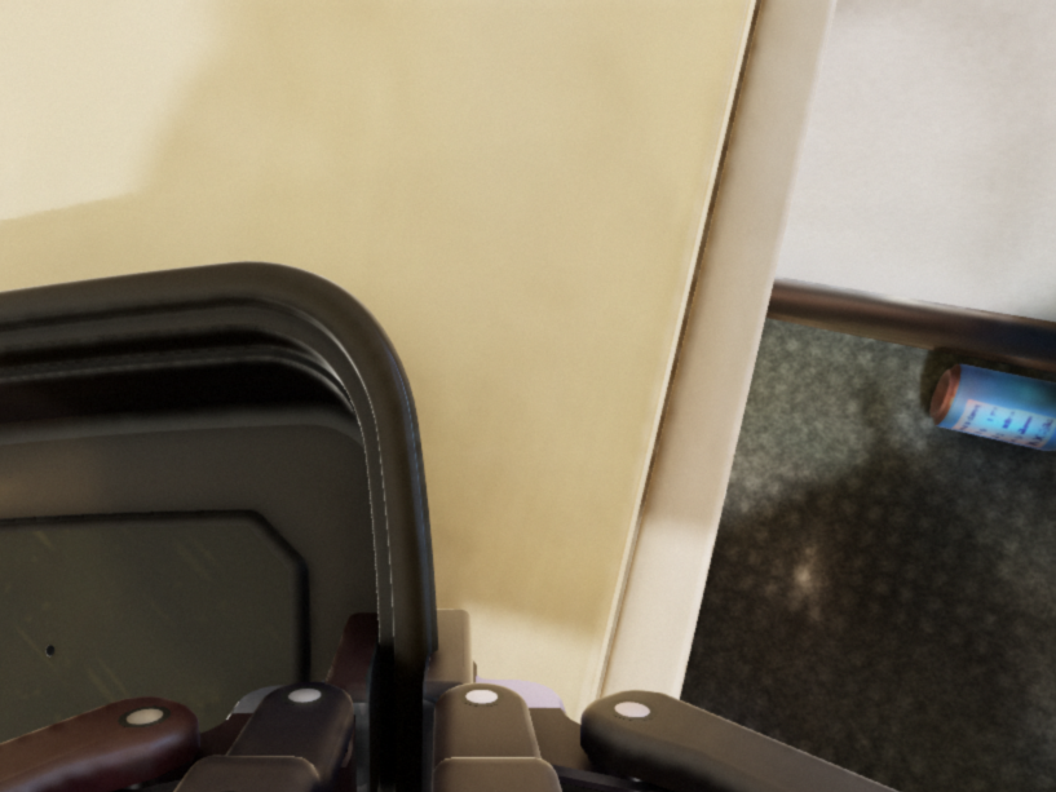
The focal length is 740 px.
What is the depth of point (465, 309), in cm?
18.3
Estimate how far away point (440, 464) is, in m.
0.18
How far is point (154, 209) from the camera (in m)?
0.22
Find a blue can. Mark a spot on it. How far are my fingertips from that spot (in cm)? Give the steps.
Where the fingertips would meet: pixel (410, 666), depth ~ 13.9 cm
Blue can: pixel (1037, 405), depth ~ 70.4 cm
Ahead = object depth - fingertip depth = 70.4 - 13.9 = 56.5 cm
Right of the fingertips ~ 57.0 cm
Down from the fingertips ~ -9.5 cm
Distance = sqrt(ahead**2 + right**2 + down**2) = sqrt(56.5**2 + 57.0**2 + (-9.5)**2) = 80.8 cm
